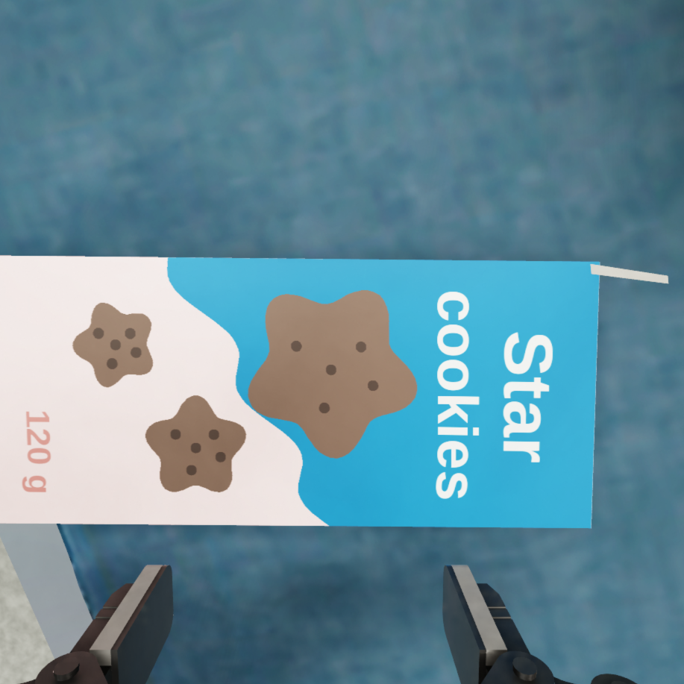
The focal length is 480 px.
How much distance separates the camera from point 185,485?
0.566 ft

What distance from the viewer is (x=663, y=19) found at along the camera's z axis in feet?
0.62

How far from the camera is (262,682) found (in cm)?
22.5

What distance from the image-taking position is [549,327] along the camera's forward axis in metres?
0.17

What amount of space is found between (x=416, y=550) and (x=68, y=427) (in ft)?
0.50

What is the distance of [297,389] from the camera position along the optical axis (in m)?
0.17

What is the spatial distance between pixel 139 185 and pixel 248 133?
5.1 cm

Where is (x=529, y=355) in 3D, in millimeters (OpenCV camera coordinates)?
(65, 5, 167)

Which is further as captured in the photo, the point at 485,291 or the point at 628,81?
the point at 628,81

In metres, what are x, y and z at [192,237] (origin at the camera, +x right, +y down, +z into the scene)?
(-0.063, -0.044, 0.199)

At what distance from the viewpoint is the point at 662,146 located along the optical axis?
196 millimetres

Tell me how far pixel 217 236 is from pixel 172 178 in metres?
0.03

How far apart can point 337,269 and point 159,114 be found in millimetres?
105

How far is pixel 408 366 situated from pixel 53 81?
0.603 feet

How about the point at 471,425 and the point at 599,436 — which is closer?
the point at 471,425

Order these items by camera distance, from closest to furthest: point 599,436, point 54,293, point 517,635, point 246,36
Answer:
point 517,635 < point 54,293 < point 246,36 < point 599,436

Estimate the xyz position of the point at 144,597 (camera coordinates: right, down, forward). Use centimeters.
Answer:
(-5.4, 7.0, 13.3)

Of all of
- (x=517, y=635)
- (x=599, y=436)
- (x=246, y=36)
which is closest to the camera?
(x=517, y=635)

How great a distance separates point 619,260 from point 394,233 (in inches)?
3.74

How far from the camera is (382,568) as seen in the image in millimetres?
218

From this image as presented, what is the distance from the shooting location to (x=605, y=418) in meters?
0.21

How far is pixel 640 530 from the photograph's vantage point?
0.22 m

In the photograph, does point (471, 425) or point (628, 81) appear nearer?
point (471, 425)
